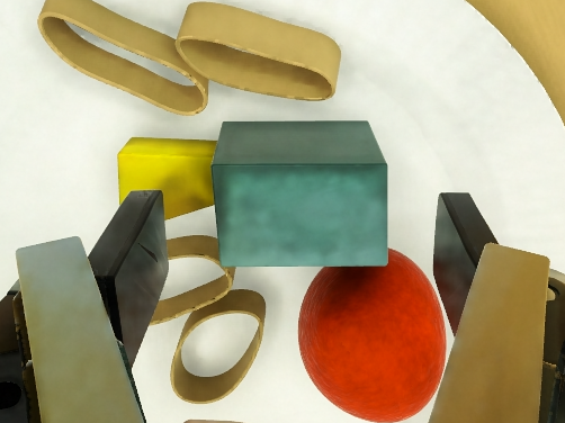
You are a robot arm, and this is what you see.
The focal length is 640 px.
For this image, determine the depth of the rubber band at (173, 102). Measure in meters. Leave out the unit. 0.171
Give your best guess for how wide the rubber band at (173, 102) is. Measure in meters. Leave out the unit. 0.018
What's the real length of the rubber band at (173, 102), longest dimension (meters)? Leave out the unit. 0.044
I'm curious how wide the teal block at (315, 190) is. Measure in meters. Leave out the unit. 0.042
